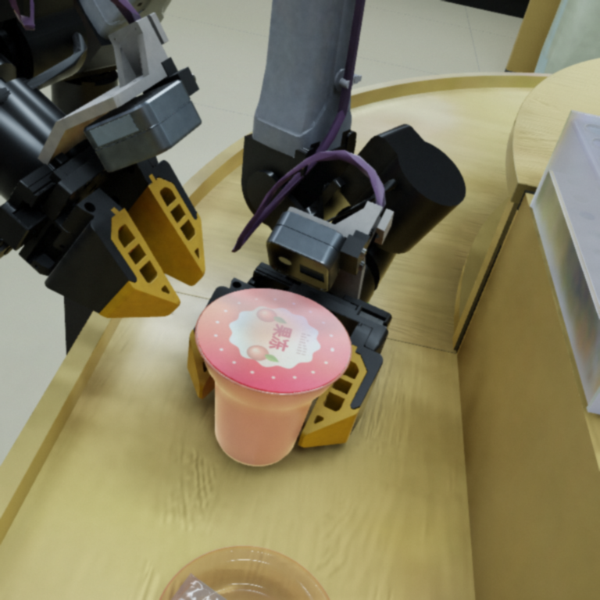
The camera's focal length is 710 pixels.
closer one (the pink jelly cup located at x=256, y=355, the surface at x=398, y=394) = the pink jelly cup located at x=256, y=355
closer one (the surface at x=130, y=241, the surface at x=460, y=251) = the surface at x=130, y=241
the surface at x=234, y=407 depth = 39.3 cm
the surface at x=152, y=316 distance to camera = 39.6 cm
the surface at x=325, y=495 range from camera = 42.2 cm
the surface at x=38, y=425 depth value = 40.3 cm
